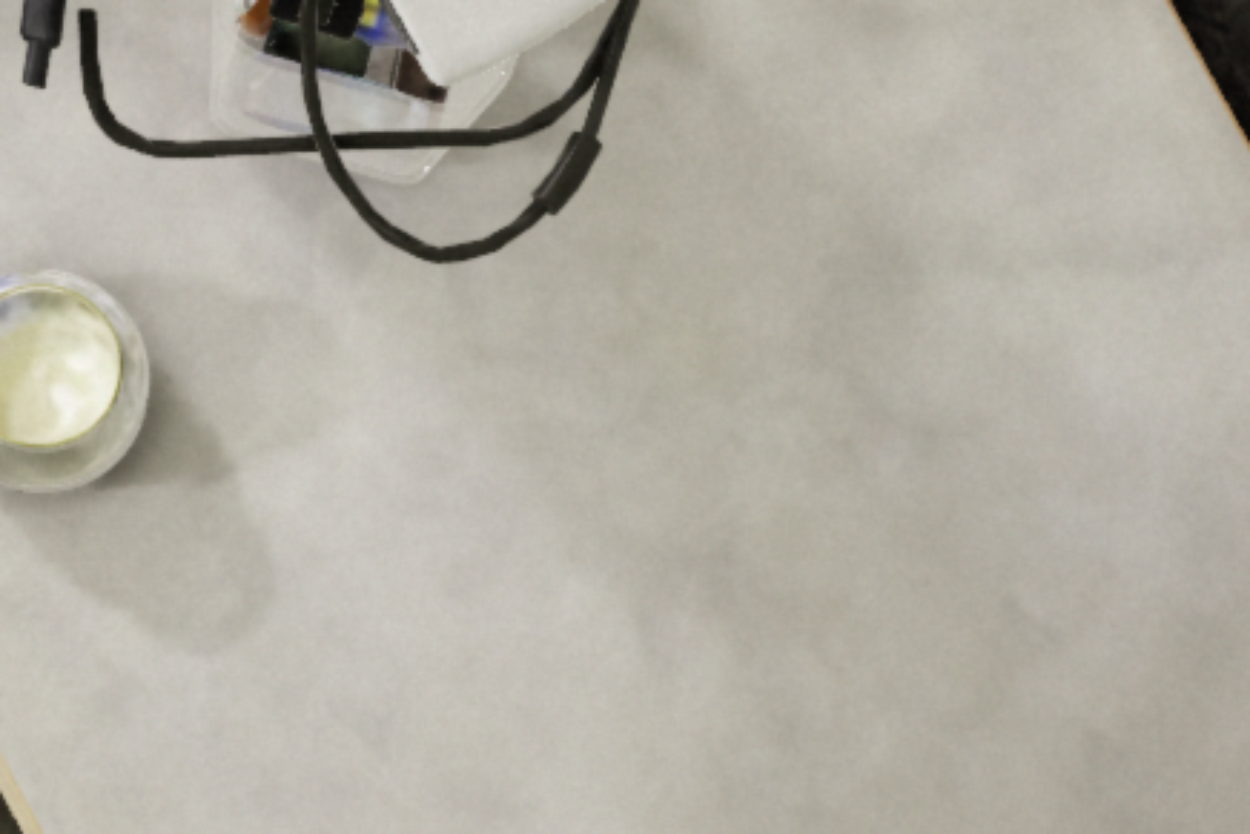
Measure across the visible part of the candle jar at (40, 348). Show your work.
Real size ≈ 8.1 cm
Edges: (40, 269), (40, 492)
Size in the image = 492 - 269 = 223 px
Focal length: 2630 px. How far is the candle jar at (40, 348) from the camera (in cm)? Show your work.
Depth = focal length * real size / size in the image = 2630 * 8.1 / 223 = 95.5 cm
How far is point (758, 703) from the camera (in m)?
1.01
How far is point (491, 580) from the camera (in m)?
1.00
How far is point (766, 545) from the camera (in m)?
1.01
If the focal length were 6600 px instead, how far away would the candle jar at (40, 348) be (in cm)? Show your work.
Depth = focal length * real size / size in the image = 6600 * 8.1 / 223 = 239.7 cm
